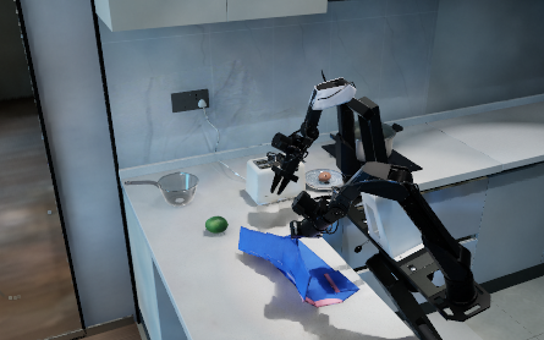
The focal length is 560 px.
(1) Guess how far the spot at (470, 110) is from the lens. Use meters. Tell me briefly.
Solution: The depth is 3.20 metres.
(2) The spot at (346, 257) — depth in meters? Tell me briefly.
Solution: 2.48 metres or so.
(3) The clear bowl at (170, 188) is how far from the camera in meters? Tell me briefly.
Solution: Roughly 2.34 metres from the viewpoint.
